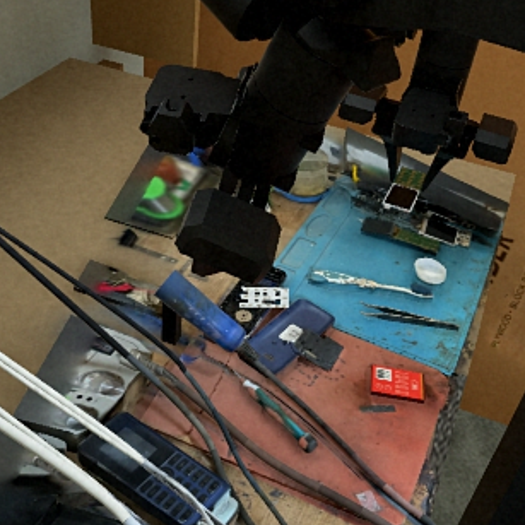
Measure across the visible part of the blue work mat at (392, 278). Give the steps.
Physical span ≈ 23.2 cm
Edge pixels: (289, 242), (476, 307)
Span in the image = sqrt((476 - 289)^2 + (307 - 242)^2) = 198 px
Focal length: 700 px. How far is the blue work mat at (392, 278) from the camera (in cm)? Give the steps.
Distance from the camera = focal length * physical span / span in the image = 700 * 23.2 / 198 = 82.0 cm
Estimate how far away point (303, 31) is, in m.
0.39
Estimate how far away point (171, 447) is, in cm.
57.0
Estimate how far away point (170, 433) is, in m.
0.61
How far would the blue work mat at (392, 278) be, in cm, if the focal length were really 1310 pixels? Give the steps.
Distance from the camera = focal length * physical span / span in the image = 1310 * 23.2 / 198 = 153.5 cm
